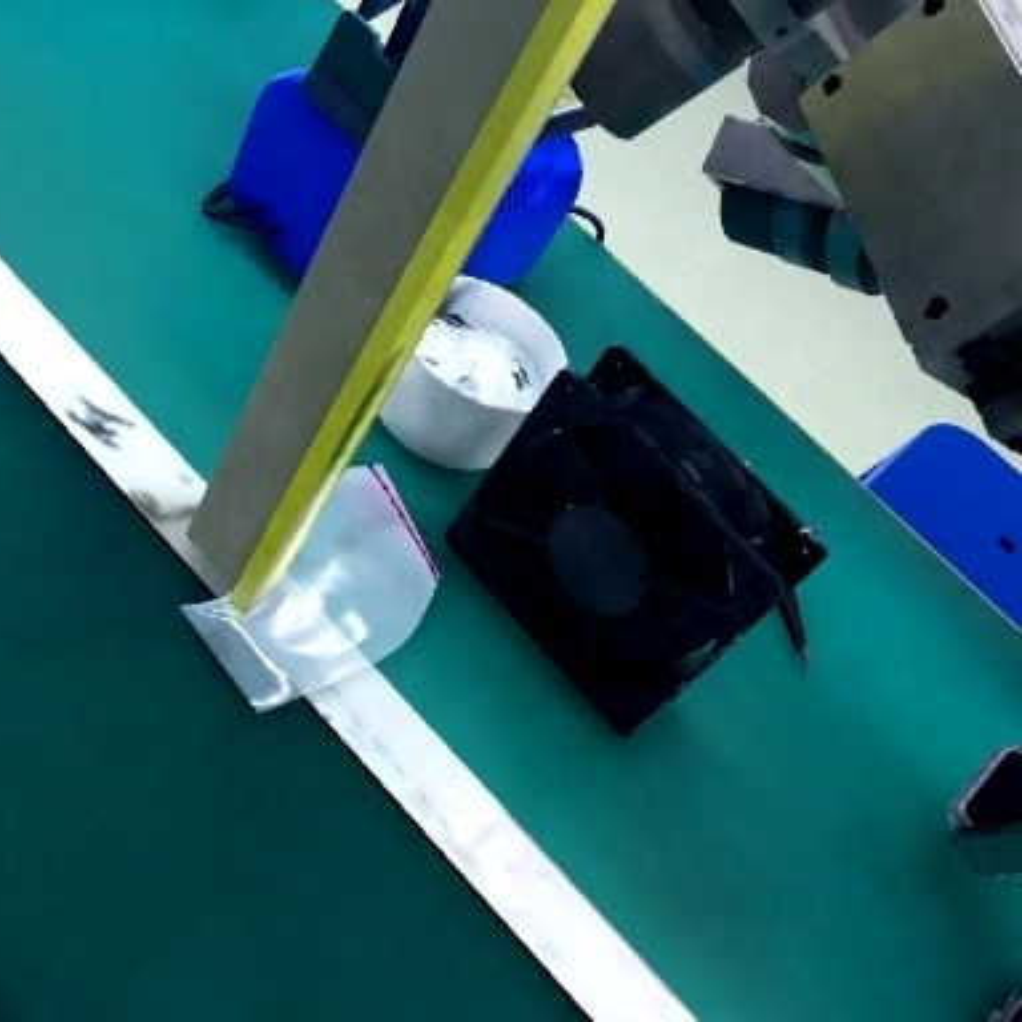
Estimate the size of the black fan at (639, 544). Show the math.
Physical size: about 12.3 cm
Edges: (524, 420), (731, 644)
Size in the image = sqrt((731 - 524)^2 + (644 - 420)^2) = 305 px
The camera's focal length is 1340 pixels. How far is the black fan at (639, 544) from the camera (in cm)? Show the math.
Distance from the camera = focal length * physical size / size in the image = 1340 * 12.3 / 305 = 54.0 cm
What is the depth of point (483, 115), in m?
0.380
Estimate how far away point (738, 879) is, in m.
0.561
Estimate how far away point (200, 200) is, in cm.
70.6
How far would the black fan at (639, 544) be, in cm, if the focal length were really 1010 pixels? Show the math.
Distance from the camera = focal length * physical size / size in the image = 1010 * 12.3 / 305 = 40.7 cm
